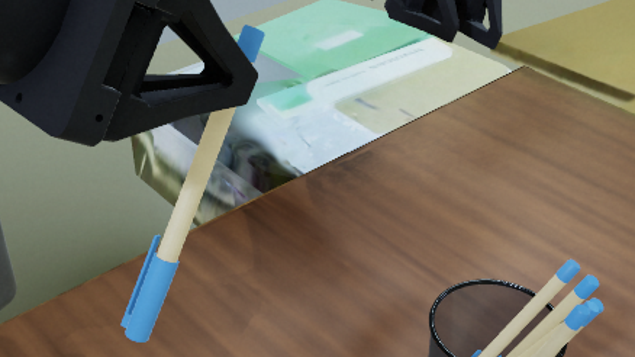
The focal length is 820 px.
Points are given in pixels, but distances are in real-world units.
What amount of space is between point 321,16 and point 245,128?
1.049 feet

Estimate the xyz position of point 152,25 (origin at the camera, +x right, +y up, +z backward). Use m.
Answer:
(-0.054, 0.050, -0.269)

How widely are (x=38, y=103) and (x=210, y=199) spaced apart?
71.3cm

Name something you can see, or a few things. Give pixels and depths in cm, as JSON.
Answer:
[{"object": "blue capped beige pen", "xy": [181, 228], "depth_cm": 34.1}]

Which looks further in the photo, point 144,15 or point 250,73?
point 250,73

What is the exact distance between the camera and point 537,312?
0.552 metres

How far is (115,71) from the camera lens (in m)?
0.266

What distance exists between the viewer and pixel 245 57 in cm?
32.4

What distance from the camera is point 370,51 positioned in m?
1.109

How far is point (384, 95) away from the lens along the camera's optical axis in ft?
3.351

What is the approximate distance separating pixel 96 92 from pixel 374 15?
1010 mm

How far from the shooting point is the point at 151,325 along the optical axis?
348 millimetres

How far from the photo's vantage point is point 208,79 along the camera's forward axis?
0.333m

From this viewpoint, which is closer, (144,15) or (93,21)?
(93,21)

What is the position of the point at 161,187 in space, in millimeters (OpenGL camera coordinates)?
(-200, -12, -1054)

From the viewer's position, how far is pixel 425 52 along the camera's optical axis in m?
1.076

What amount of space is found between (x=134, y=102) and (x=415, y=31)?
92.4 cm

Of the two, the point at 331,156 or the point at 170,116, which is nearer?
the point at 170,116
